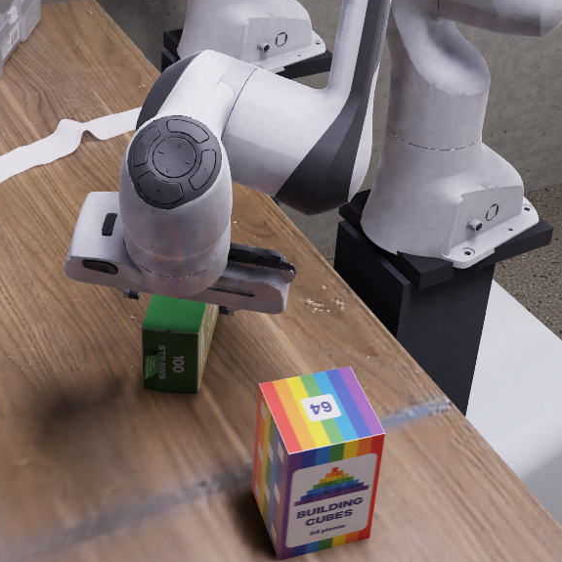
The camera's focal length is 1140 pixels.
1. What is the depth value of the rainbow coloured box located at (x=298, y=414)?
95.8 centimetres
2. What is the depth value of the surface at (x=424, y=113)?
122.4 centimetres
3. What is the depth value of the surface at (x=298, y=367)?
119.0 centimetres
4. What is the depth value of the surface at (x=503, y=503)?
106.0 centimetres
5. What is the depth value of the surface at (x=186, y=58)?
93.3 centimetres
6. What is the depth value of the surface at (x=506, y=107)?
283.1 centimetres
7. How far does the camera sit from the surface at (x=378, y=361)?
120.4 centimetres
